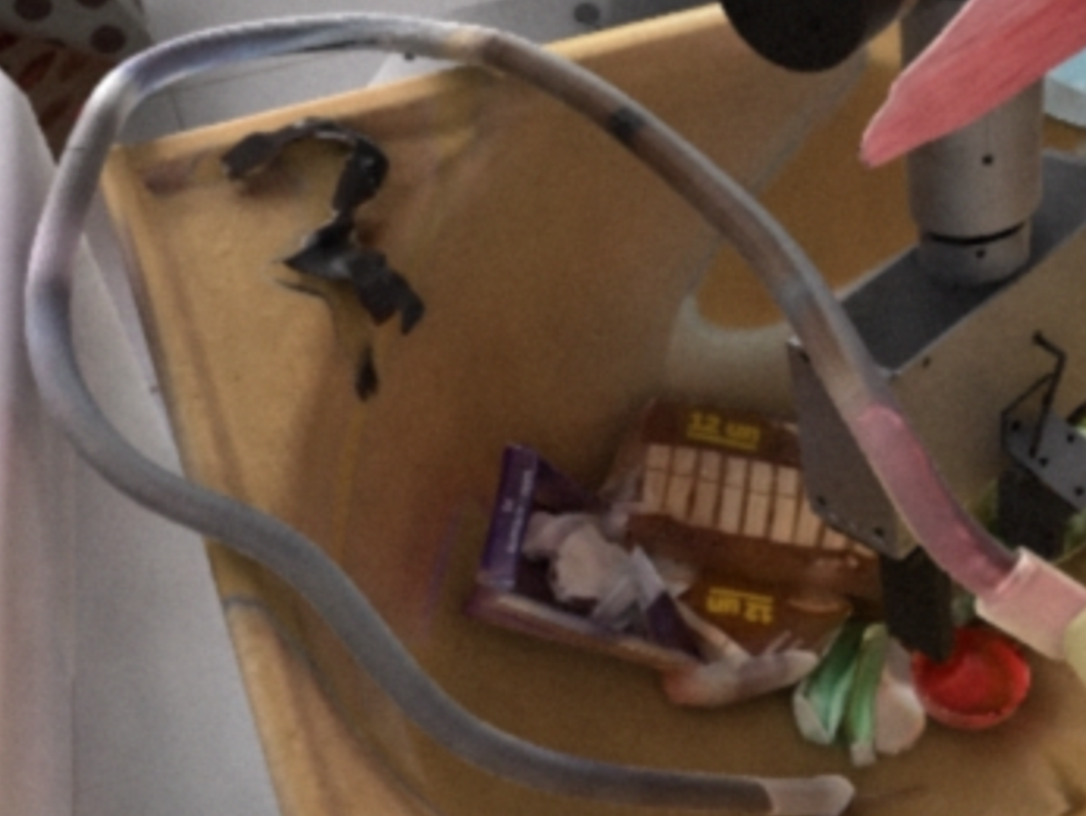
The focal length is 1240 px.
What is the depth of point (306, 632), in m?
0.441
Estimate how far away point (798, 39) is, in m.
0.324
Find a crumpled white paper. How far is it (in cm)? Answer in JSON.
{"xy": [585, 550], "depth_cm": 60.1}
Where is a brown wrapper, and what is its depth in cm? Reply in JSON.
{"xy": [770, 638], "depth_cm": 60.1}
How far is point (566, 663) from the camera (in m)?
0.605
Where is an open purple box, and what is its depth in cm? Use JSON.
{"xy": [506, 575], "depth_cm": 54.2}
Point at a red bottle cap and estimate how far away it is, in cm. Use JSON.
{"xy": [968, 682], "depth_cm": 60.1}
